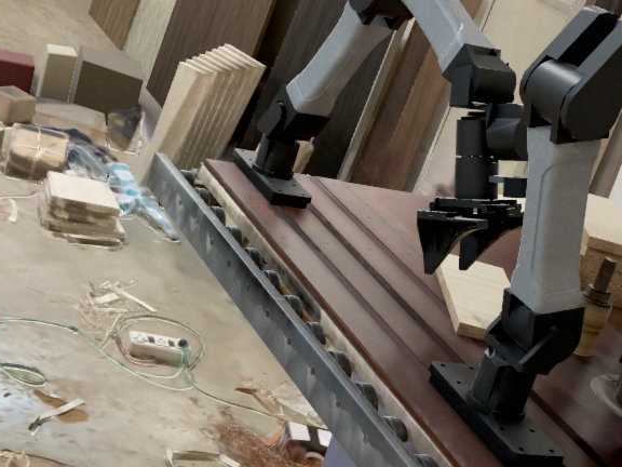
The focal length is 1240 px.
Seen from the camera, point column 472, row 225 lies at a depth of 1.59 m.
The roller rail at pixel column 231, row 262 lies at roughly 1.75 m from the camera.
The depth at the white power strip at pixel column 132, row 338 is 3.46 m.
The nearer to the camera, of point column 408, row 218 and point column 273, row 440, is point column 408, row 218.
Point column 408, row 218 lies at a distance from the white power strip at pixel column 132, row 338 of about 1.57 m.
